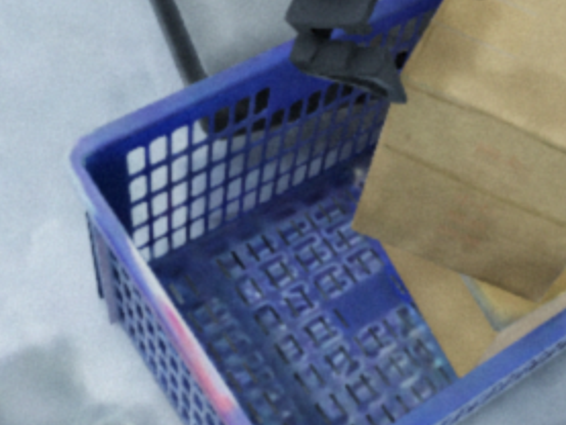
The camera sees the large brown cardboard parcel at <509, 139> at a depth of 0.739 m.
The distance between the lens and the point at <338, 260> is 1.090 m.
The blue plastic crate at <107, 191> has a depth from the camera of 0.894 m.
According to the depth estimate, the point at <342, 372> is 1.030 m from the camera.
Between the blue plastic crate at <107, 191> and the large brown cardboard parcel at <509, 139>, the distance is 0.353 m.
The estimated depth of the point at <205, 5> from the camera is 1.016 m.
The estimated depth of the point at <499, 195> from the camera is 0.800 m.
